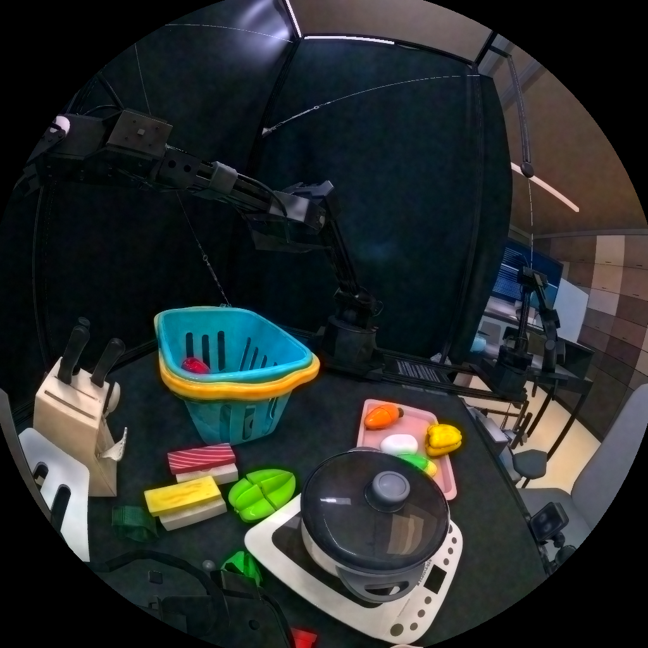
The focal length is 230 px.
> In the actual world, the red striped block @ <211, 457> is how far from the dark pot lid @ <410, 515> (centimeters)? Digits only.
20.4
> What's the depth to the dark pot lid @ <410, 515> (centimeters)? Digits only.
11.2
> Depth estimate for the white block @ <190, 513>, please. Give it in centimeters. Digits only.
14.0
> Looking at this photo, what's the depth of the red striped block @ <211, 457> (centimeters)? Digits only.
20.5
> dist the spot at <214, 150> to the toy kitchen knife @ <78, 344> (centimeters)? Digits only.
59.3
